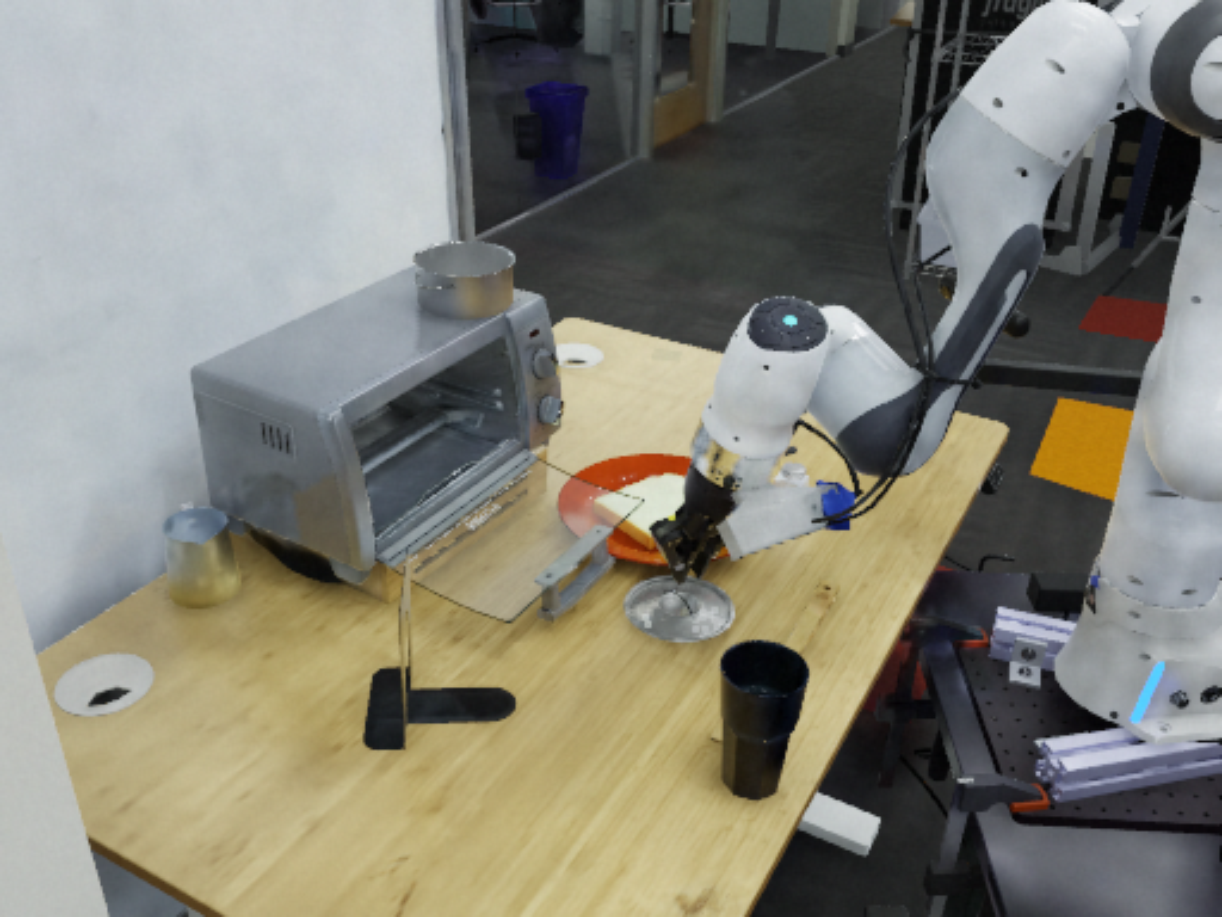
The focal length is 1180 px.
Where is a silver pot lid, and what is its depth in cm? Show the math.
Location: (662, 614)
Endpoints: (623, 608), (734, 608)
Size in pixels = 734 - 623 = 111 px
Physical size ~ 12.3 cm
Depth = focal length * physical size / size in pixels = 1180 * 12.3 / 111 = 130.8 cm
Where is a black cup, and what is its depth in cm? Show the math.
Location: (762, 686)
Endpoints: (763, 639), (763, 797)
Size in pixels = 797 - 639 = 158 px
Physical size ~ 14.1 cm
Depth = focal length * physical size / size in pixels = 1180 * 14.1 / 158 = 105.3 cm
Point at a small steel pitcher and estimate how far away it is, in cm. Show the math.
Location: (208, 576)
Endpoints: (198, 509), (206, 608)
Size in pixels = sqrt((206 - 198)**2 + (608 - 509)**2) = 99 px
Physical size ~ 11.0 cm
Depth = focal length * physical size / size in pixels = 1180 * 11.0 / 99 = 131.1 cm
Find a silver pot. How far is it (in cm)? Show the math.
Location: (480, 290)
Endpoints: (413, 280), (513, 280)
Size in pixels = 513 - 413 = 100 px
Physical size ~ 11.6 cm
Depth = focal length * physical size / size in pixels = 1180 * 11.6 / 100 = 136.9 cm
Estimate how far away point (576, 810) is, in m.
1.040
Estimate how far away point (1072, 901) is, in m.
1.086
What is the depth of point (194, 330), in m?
1.357
